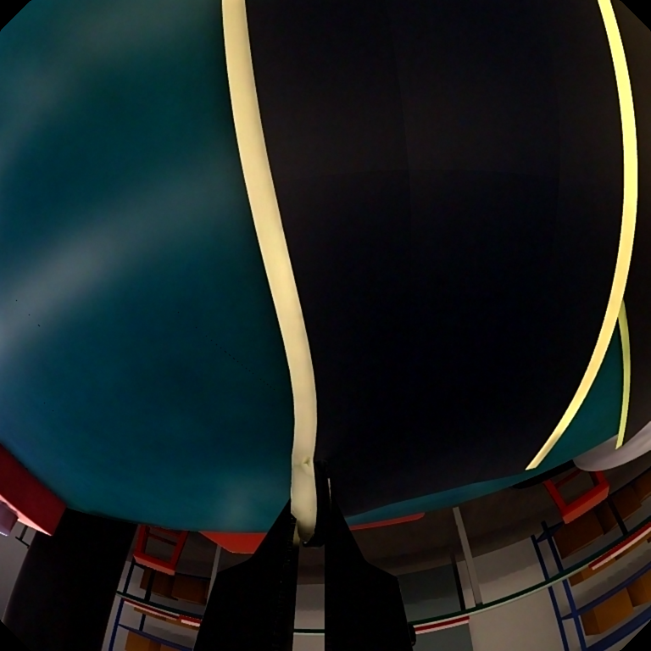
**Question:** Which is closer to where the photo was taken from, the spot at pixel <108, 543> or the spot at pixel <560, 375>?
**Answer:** spot at pixel <560, 375>

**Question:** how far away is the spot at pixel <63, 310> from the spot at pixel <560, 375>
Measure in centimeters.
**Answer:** 14.5

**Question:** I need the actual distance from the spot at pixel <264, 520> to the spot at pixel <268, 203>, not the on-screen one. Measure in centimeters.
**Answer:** 13.5

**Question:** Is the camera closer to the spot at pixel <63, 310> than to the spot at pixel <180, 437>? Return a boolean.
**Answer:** true

